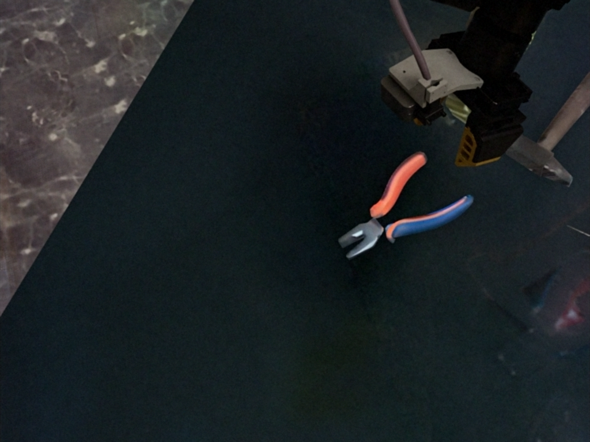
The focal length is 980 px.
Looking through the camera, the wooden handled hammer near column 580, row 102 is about 110.8 cm away.
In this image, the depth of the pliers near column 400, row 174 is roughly 110.4 cm.
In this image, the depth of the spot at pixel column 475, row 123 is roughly 89.3 cm.
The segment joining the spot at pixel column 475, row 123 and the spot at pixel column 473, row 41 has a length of 7.4 cm.
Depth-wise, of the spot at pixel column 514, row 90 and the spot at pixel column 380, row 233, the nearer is the spot at pixel column 514, row 90.
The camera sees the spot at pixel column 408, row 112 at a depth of 87.4 cm.
